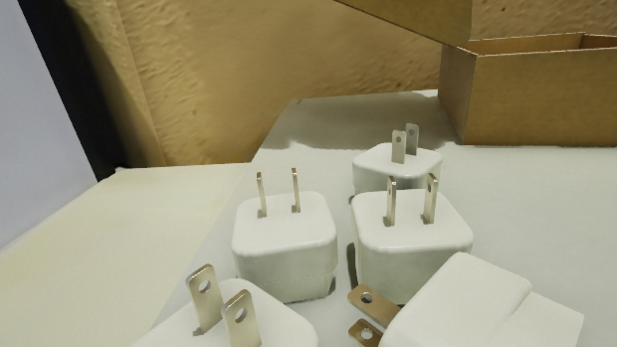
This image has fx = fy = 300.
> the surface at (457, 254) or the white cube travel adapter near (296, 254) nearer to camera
the surface at (457, 254)
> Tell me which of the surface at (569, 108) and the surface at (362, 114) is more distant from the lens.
the surface at (362, 114)
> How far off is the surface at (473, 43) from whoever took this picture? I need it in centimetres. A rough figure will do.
33 cm
